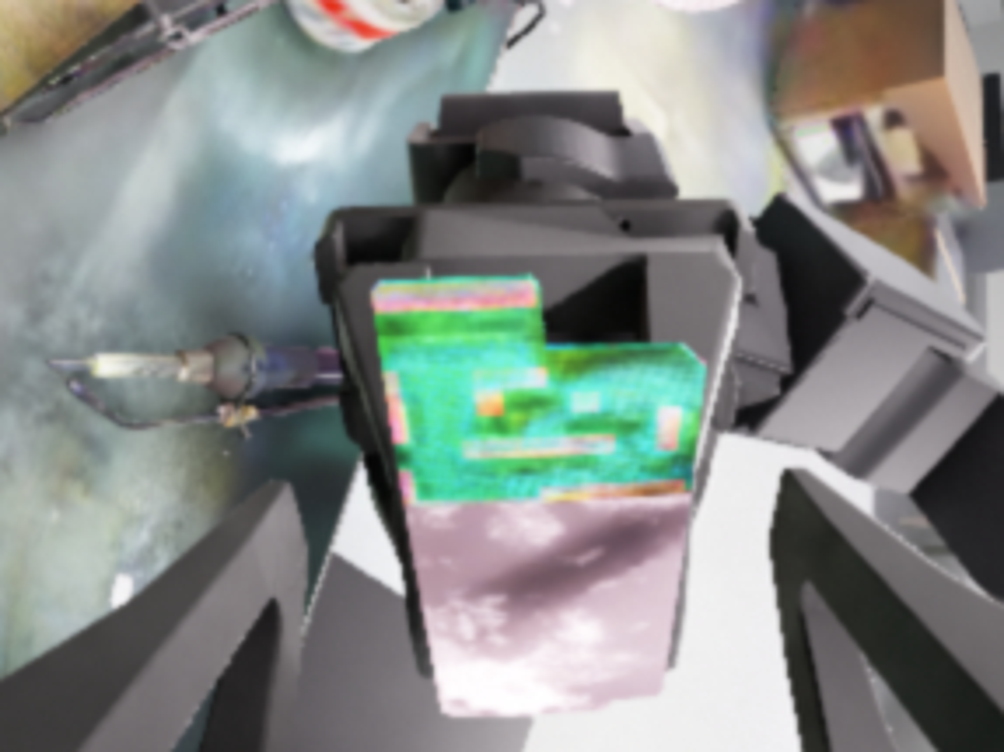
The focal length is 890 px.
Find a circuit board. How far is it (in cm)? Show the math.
Position in the image: (589, 463)
Endpoints: (402, 499), (692, 487)
Span in the image = sqrt((692 - 402)^2 + (499 - 487)^2) = 290 px
Real span: about 3.9 cm
Depth = focal length * real span / span in the image = 890 * 3.9 / 290 = 12.0 cm
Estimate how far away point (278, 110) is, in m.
0.41
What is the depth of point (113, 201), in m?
0.34
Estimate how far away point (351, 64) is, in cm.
45.5
